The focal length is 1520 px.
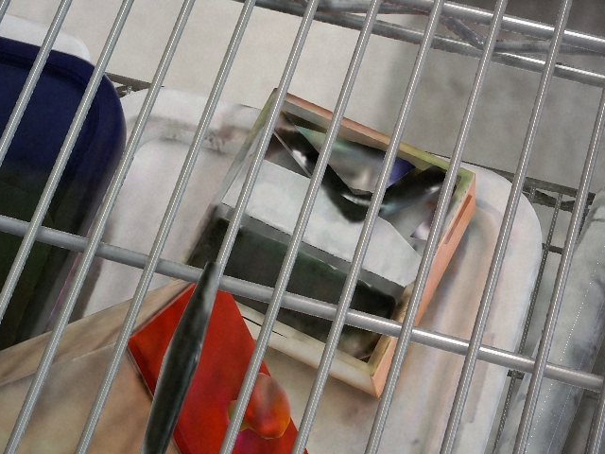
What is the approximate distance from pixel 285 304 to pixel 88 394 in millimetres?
165

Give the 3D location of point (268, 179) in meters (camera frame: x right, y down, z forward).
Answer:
(-0.019, -0.028, 0.877)

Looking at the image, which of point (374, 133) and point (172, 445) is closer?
point (172, 445)

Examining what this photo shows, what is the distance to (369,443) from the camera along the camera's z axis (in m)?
0.438

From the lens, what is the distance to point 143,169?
96.2cm

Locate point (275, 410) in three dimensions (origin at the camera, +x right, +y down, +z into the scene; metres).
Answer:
(-0.011, 0.075, 0.622)

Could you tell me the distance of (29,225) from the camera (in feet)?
1.545

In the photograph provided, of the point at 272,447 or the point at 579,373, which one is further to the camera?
the point at 272,447

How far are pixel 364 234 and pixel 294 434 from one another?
0.751 ft

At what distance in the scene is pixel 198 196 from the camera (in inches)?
37.47

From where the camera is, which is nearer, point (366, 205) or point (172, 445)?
point (172, 445)

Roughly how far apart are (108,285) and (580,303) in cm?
32.6

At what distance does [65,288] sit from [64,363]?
322 mm

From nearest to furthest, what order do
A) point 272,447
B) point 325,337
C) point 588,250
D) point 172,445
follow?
point 172,445 < point 272,447 < point 325,337 < point 588,250

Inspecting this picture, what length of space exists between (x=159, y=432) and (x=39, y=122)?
48.1 cm

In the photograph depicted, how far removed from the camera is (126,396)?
59.5 centimetres

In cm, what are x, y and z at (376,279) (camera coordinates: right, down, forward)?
(4.2, 3.0, 87.0)

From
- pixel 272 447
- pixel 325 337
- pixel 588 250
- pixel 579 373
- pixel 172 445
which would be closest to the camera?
pixel 579 373

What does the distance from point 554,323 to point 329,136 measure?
0.303 feet

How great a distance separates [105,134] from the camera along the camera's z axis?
883 mm

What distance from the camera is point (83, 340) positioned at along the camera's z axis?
62.9 centimetres

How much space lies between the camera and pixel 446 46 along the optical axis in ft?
1.732

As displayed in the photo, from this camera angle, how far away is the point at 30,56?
914 mm
